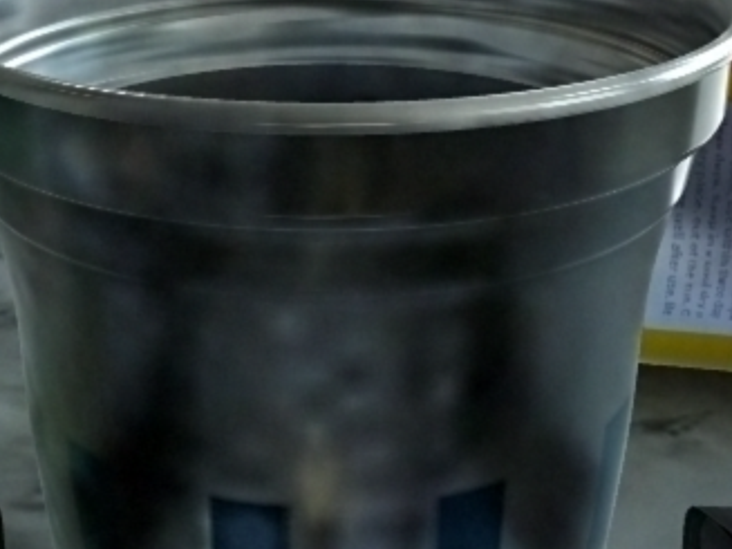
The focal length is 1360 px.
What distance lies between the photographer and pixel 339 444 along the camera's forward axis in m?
0.136

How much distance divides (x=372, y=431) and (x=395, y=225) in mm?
26

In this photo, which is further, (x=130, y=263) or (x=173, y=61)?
(x=173, y=61)

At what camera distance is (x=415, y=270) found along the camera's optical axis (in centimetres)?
12.5

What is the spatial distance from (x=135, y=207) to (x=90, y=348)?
0.024 m

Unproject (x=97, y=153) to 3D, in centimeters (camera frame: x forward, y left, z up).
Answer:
(12.1, 2.4, 1.1)

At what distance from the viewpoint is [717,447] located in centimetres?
30.5

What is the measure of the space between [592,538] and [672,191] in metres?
0.045

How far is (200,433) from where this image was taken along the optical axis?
0.452ft

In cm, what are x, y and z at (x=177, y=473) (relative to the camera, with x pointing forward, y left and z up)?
(14.1, 2.0, -2.1)

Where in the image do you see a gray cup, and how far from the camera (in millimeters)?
(256,444), 137 millimeters

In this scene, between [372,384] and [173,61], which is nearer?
[372,384]

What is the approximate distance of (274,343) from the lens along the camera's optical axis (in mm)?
130

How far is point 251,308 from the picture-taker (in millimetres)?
128

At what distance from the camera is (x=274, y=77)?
0.673 ft

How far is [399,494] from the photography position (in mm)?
140
